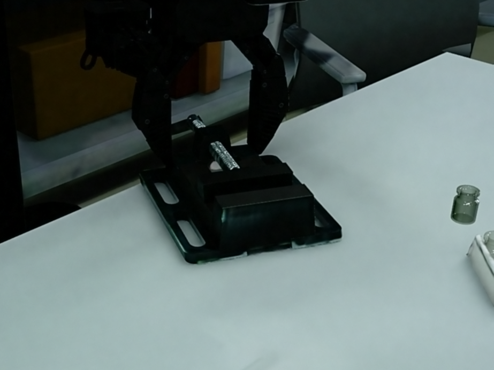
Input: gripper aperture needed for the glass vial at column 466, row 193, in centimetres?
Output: 2.1 cm
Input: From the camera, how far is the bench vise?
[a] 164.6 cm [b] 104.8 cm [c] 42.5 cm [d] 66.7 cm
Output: d
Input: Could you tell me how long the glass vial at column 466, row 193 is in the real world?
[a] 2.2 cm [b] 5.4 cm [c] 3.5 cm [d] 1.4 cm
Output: c
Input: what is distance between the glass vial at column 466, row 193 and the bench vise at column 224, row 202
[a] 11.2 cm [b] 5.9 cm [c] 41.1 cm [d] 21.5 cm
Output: d
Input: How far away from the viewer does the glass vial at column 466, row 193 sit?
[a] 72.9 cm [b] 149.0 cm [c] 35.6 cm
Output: a
